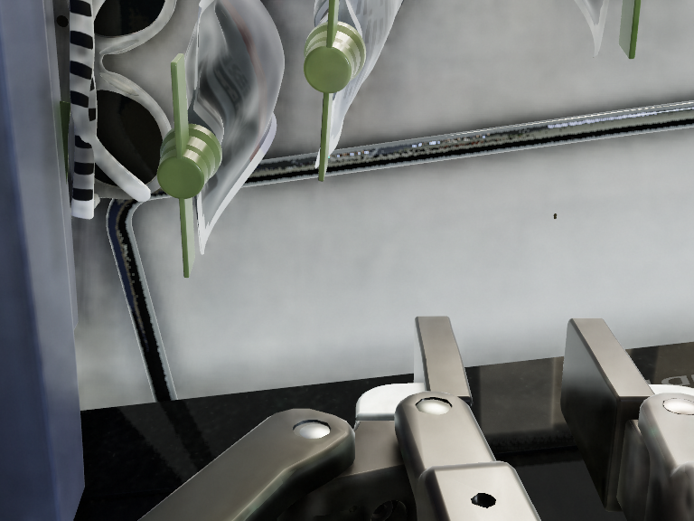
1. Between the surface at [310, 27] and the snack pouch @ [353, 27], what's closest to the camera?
The snack pouch @ [353, 27]
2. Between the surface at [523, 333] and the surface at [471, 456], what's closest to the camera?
The surface at [471, 456]
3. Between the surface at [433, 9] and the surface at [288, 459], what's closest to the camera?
The surface at [288, 459]
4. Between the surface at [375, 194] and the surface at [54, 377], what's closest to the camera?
The surface at [54, 377]
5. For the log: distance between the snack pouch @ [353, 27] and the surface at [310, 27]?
About 0.109 metres
